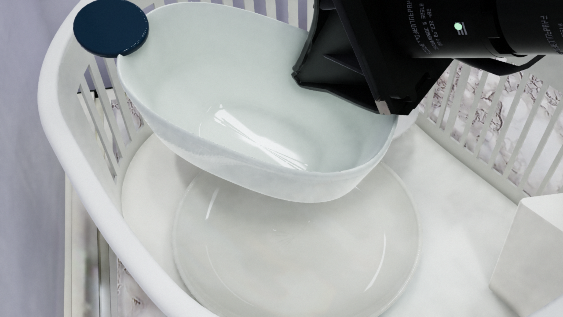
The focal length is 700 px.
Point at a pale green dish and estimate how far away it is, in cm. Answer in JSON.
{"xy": [189, 72], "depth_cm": 44.4}
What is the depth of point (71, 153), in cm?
40.8
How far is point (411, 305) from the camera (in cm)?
51.0
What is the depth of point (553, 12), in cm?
26.5
